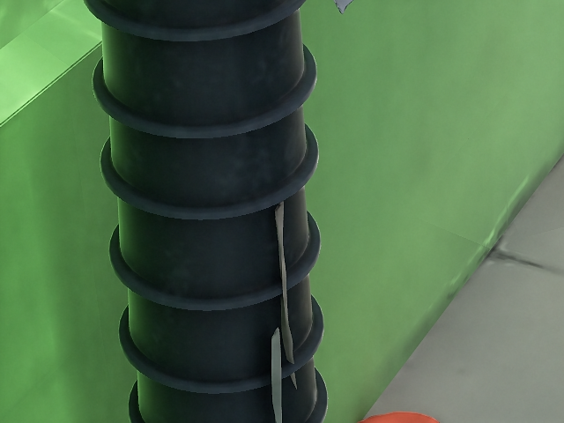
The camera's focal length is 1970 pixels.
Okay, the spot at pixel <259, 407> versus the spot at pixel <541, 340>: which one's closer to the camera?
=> the spot at pixel <259, 407>
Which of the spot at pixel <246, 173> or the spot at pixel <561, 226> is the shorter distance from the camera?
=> the spot at pixel <246, 173>
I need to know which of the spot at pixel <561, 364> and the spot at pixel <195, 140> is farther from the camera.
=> the spot at pixel <561, 364>
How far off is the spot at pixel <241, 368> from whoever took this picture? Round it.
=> ~0.74 m
